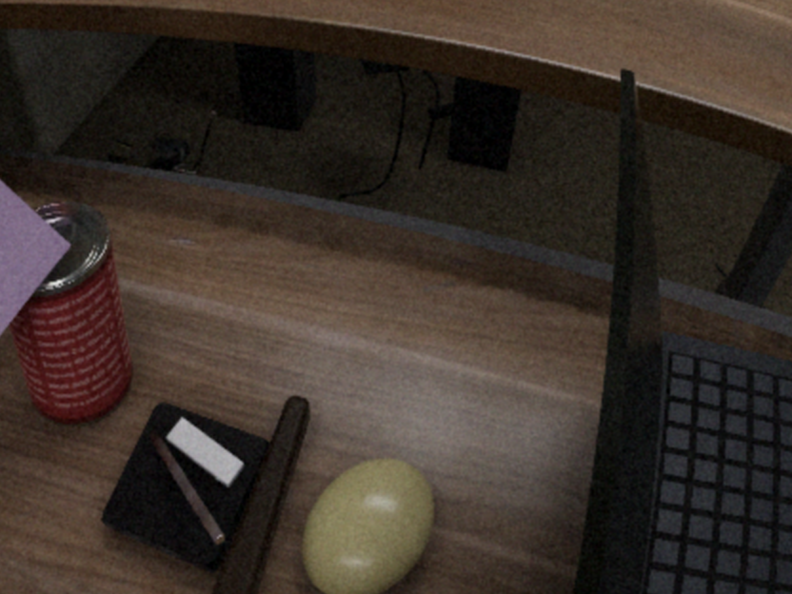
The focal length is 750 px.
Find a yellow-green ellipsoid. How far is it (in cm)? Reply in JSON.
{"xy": [351, 541], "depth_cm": 34.8}
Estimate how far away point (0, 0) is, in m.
0.485
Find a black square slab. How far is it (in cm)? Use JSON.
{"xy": [162, 484], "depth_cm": 39.2}
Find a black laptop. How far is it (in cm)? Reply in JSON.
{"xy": [707, 509], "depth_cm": 36.2}
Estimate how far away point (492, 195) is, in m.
1.582
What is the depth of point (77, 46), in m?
1.680
